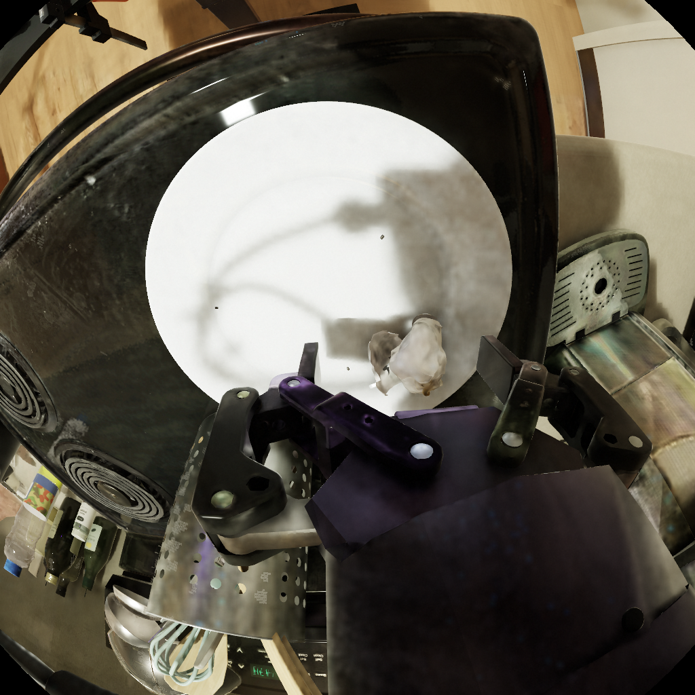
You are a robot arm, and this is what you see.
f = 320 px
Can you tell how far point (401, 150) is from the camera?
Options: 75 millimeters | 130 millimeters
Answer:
130 millimeters
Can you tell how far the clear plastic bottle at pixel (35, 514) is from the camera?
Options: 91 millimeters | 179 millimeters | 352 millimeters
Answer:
352 millimeters
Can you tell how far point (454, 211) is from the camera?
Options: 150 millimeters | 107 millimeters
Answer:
150 millimeters
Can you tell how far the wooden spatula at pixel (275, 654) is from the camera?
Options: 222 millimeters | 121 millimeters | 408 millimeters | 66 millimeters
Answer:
121 millimeters
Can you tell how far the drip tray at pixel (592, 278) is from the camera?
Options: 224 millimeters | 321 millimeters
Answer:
224 millimeters
